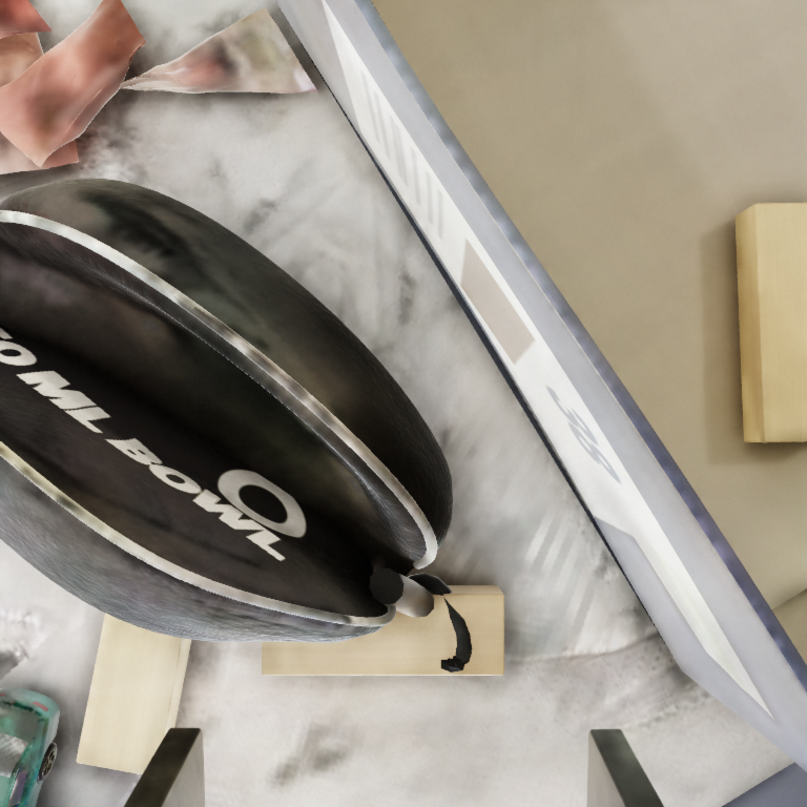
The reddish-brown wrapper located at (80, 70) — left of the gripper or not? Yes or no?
yes
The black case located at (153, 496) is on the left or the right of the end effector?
left
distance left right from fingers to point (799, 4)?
right 13.8 cm
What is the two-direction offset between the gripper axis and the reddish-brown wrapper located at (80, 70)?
left 10.1 cm, up 18.0 cm
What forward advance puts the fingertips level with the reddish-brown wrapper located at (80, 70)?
7.6 cm
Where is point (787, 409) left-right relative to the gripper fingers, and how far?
right 12.3 cm
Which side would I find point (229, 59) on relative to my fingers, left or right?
left
